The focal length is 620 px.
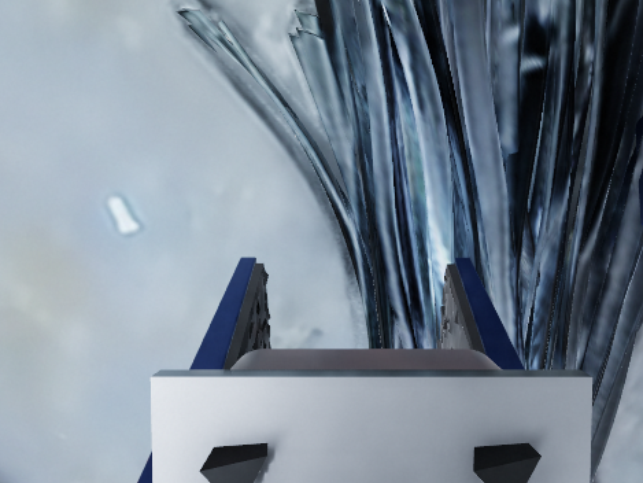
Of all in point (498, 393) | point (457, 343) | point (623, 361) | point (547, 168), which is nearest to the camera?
point (498, 393)

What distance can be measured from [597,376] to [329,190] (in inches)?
3.67

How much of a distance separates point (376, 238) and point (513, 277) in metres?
0.037

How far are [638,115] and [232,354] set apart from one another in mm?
112

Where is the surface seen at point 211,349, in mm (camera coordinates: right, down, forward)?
(-20, 20, 113)

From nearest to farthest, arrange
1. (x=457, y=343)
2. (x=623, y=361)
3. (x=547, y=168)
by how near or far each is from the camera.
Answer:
(x=457, y=343)
(x=547, y=168)
(x=623, y=361)

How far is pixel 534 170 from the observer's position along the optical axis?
147mm

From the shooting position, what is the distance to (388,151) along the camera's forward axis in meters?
0.144

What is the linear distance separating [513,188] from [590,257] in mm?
31

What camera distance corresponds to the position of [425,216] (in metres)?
0.160

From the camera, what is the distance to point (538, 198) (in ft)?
0.503

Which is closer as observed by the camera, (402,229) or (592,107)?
(592,107)

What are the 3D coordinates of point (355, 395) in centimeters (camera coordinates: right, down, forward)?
(0.2, 0.9, 3.7)

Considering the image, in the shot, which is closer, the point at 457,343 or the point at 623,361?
the point at 457,343

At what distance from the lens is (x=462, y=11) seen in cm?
13.1

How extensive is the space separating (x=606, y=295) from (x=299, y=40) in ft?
0.339

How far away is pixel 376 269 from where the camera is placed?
162 mm

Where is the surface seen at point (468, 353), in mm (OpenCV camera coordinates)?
(13, 10, 52)

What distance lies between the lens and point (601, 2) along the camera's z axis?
0.129m

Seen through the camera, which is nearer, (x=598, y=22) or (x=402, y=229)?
(x=598, y=22)

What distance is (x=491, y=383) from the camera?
0.037m

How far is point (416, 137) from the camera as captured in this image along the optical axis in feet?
0.507

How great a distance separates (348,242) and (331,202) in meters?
0.012
